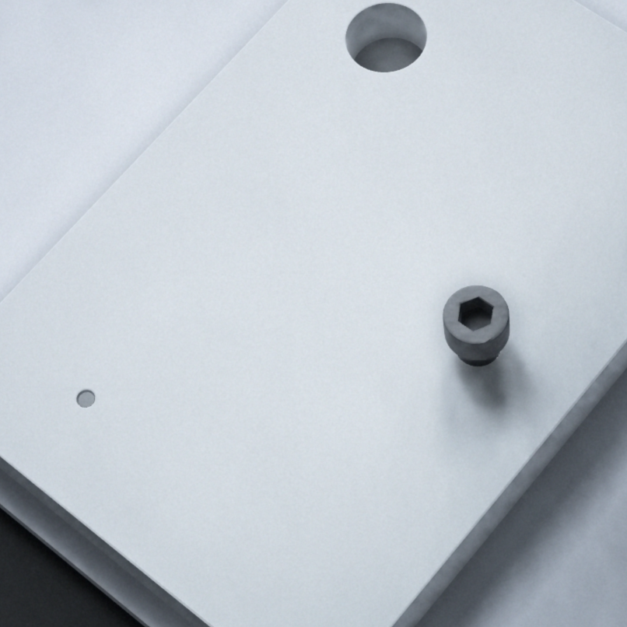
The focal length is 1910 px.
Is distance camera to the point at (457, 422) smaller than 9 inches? No
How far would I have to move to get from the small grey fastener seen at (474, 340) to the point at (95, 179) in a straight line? Just about 4.0 inches.
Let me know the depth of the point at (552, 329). The camera is 14.5 inches from the point at (552, 329).
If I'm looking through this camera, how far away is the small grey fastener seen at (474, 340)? It's about 13.9 inches away.
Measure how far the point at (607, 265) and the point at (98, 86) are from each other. Straight line: 4.8 inches.
